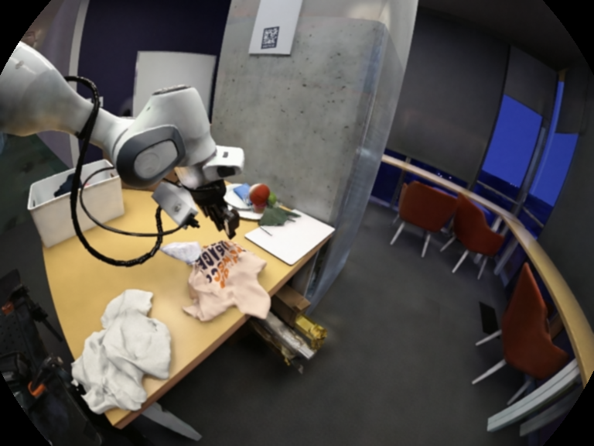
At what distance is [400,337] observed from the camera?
4.271 ft

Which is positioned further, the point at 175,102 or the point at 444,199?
the point at 444,199

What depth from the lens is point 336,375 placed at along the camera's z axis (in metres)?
1.038

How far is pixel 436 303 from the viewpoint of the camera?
5.295ft

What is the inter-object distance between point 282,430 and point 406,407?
0.679 m

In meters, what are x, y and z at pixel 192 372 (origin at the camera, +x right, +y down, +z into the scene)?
(-0.528, 0.750, 0.897)

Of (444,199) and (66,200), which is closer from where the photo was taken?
(66,200)

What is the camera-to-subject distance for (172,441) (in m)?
0.555

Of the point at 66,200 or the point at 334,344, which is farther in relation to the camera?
the point at 334,344

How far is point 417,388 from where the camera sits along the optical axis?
38.02 inches

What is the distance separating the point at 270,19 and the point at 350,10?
339 millimetres

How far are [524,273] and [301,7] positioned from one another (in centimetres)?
182.5

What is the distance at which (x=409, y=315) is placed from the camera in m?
1.481

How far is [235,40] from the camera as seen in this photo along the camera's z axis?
78.8 centimetres

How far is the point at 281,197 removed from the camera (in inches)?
38.56

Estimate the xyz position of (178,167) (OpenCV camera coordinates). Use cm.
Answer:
(-20.2, -9.4, 34.6)

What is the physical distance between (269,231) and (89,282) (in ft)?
1.980
